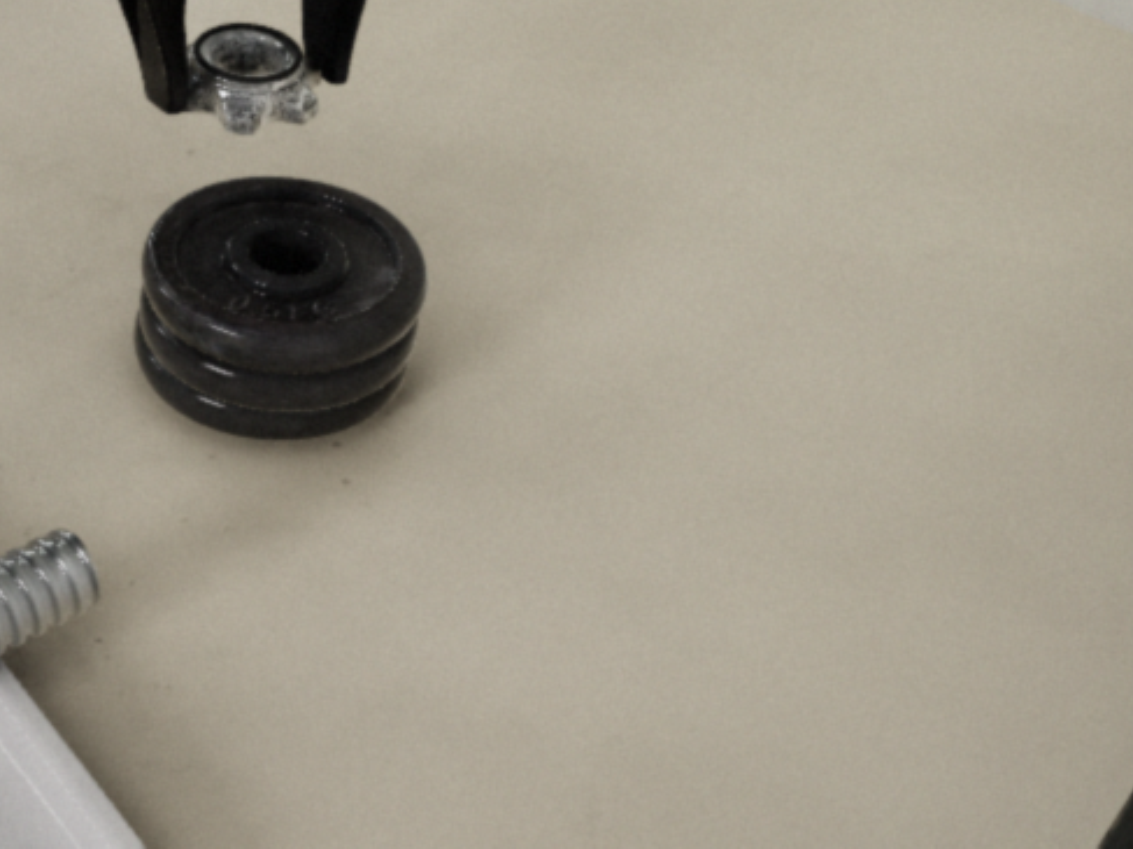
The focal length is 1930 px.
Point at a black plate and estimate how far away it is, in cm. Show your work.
Pixel: (261, 226)
Endpoints: (142, 275), (427, 275)
Size in pixels = 427 - 142 = 285 px
Real size ~ 9.2 cm
Distance from the camera = focal length * real size / size in pixels = 1930 * 9.2 / 285 = 62.3 cm
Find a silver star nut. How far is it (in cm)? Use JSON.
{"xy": [243, 56], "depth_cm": 67.2}
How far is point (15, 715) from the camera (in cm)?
50.6
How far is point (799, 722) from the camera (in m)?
0.55
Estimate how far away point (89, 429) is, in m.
0.62
